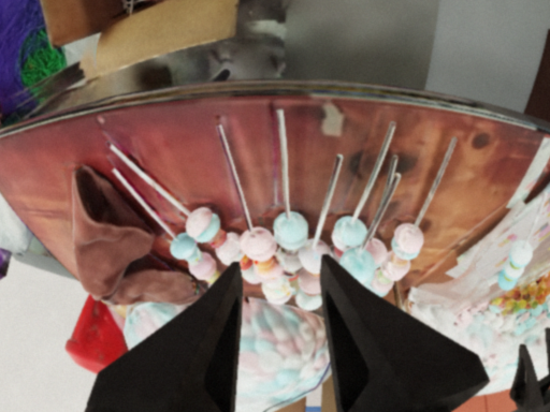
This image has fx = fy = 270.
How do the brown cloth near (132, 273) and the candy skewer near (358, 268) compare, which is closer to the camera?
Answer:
candy skewer
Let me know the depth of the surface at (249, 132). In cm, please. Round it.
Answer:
16
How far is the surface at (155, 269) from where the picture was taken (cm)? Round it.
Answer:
26
